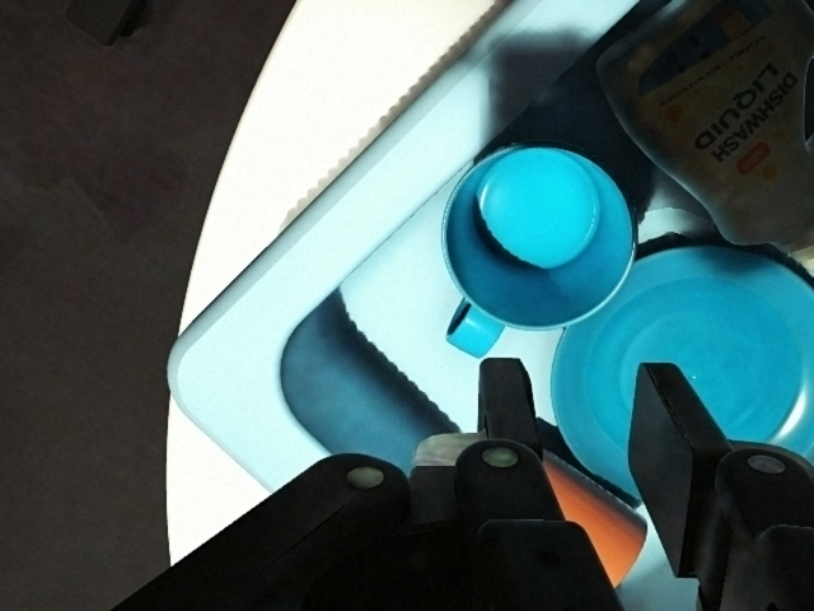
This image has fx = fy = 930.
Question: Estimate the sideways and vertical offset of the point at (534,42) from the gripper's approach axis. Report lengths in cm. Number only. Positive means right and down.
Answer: (0.1, -6.0)

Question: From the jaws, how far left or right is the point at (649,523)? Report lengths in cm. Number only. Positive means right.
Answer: 5.9

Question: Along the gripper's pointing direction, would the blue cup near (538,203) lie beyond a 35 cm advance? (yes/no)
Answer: no

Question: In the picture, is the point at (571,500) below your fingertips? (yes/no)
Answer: yes

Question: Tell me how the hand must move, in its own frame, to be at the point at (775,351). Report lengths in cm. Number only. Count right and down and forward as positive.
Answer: (9.5, 4.6, 14.3)

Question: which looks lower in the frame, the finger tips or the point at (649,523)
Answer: the point at (649,523)

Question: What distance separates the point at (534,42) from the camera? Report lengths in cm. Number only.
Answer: 24.0

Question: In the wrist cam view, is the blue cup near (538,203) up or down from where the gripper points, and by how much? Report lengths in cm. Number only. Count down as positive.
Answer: -0.5

